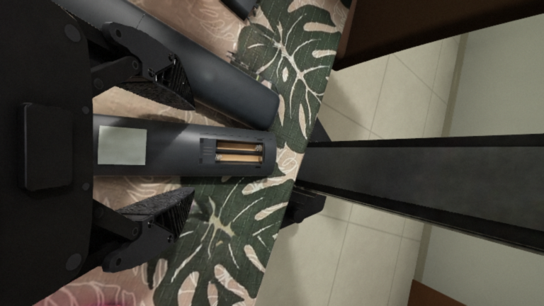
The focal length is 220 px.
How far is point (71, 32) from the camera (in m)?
0.06
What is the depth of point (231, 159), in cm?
21.4
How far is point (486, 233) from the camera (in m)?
0.29
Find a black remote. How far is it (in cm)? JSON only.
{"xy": [132, 144], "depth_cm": 16.9}
